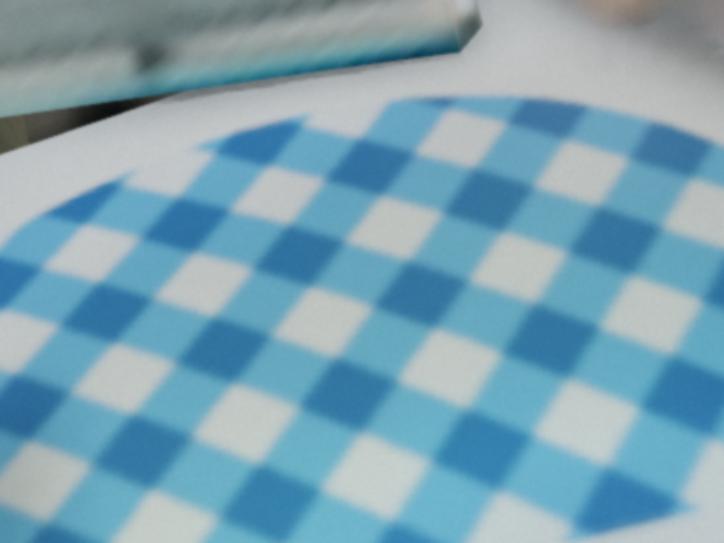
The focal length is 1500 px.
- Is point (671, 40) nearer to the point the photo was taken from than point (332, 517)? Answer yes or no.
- No
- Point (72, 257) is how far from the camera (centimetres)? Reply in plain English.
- Point (72, 257) has a depth from the camera of 17.6 cm.
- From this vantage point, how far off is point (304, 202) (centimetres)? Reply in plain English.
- Point (304, 202) is at a depth of 17.5 cm.
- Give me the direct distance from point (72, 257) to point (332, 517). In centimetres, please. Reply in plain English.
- The 3D distance between point (72, 257) and point (332, 517) comes to 4.6 cm.
